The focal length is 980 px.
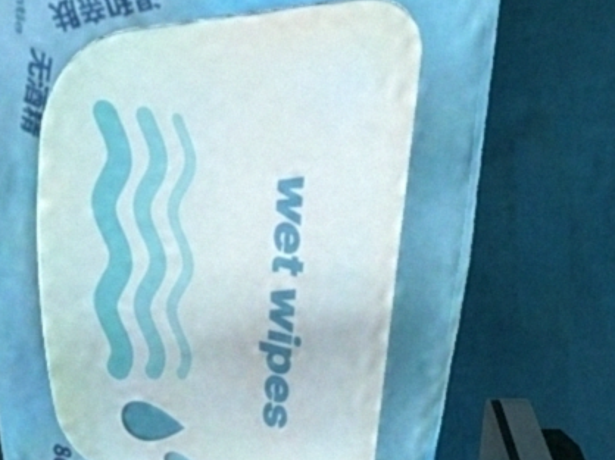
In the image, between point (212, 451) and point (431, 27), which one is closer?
point (431, 27)

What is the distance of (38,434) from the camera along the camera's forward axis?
0.230m

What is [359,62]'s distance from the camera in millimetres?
192

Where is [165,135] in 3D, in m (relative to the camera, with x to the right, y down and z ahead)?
(-0.028, -0.019, 0.198)

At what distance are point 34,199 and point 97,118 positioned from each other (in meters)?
0.025

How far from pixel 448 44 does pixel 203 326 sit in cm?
7.9

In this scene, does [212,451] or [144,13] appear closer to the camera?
[144,13]

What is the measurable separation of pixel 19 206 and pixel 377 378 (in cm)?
8.7

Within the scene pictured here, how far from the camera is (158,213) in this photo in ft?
0.670

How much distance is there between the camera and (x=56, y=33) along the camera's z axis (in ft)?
0.633

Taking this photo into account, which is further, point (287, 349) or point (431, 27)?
point (287, 349)

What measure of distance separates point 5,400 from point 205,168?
0.077m

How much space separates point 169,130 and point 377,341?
65mm

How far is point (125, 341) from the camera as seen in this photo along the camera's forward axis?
21.6cm

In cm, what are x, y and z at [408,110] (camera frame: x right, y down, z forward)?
(2.0, -2.3, 19.6)

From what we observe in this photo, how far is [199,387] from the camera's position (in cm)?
22.1

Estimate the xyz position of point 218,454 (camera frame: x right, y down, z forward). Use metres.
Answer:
(-0.021, 0.053, 0.229)

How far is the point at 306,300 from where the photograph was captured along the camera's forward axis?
213 millimetres

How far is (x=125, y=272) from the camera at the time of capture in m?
0.209

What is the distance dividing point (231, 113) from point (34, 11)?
1.66 inches

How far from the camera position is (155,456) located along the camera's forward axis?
0.229 m
